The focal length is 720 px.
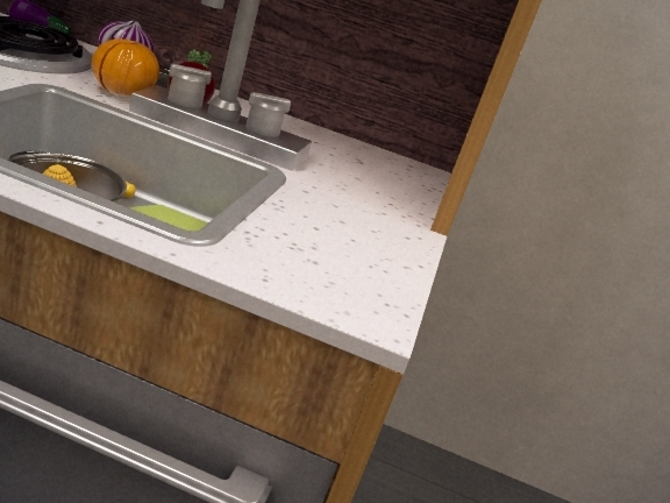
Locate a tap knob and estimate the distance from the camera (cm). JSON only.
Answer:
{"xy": [187, 97], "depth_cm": 64.9}

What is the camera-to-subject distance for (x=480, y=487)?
120.9 centimetres

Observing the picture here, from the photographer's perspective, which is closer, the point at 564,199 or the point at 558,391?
the point at 564,199

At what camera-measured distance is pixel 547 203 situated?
1.07m

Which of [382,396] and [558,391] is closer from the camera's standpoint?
[382,396]

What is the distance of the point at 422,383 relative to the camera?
1.23 m

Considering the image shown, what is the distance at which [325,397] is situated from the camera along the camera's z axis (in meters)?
0.45

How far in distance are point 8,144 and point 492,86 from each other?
40.3cm

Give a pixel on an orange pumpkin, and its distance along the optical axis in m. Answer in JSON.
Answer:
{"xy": [123, 62], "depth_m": 0.658}

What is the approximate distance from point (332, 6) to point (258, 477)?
48.7cm

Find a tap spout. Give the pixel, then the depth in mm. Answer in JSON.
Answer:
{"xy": [226, 108], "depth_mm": 644}

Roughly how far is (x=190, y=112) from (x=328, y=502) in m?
0.36

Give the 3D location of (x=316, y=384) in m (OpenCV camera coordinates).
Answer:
(-0.011, 0.083, 0.445)

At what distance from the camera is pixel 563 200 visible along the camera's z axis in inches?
41.95

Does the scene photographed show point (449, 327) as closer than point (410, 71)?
No

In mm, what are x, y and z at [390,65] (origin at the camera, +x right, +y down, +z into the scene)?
(58, -194, 751)

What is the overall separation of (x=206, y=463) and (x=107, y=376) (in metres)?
0.09

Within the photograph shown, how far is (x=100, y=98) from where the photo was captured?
66.7 centimetres

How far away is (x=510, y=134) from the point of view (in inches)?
41.33

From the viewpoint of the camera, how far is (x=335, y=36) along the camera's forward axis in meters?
0.75
